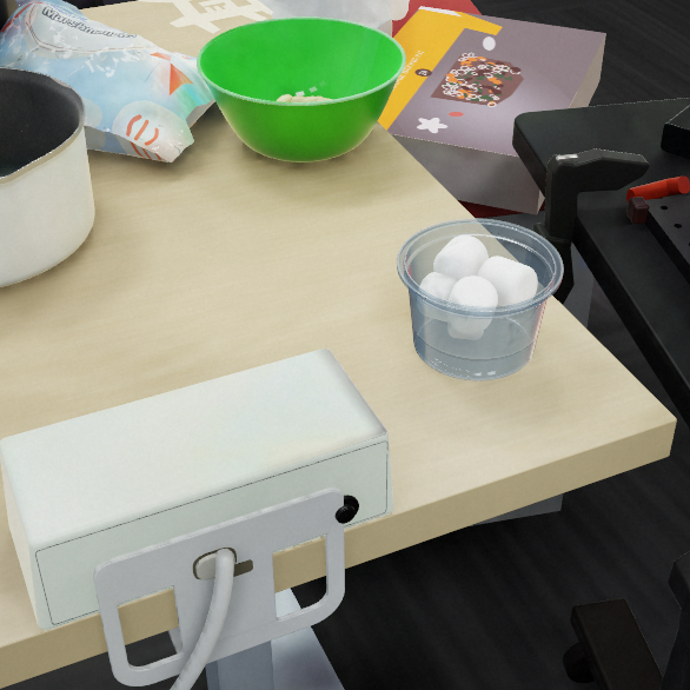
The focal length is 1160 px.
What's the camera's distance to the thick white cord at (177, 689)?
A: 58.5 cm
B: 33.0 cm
A: 58.5 cm

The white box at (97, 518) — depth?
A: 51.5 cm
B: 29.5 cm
A: 51.5 cm

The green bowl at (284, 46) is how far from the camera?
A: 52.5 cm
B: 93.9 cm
B: 93.9 cm

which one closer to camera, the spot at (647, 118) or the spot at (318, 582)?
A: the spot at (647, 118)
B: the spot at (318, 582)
A: the spot at (647, 118)

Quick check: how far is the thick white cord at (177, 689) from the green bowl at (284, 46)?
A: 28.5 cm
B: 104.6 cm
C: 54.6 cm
C: 54.6 cm

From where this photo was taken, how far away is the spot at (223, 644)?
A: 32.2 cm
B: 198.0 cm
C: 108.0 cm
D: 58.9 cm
D: 58.9 cm

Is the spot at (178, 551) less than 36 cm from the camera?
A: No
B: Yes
A: No

